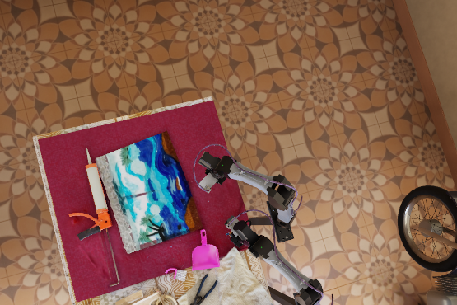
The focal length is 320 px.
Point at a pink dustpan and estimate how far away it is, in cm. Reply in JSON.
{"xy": [202, 258], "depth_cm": 149.6}
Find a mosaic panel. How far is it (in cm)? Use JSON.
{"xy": [170, 204], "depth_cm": 150.2}
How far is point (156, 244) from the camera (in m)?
1.484
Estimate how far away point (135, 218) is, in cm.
147.9
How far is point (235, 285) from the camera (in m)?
1.500
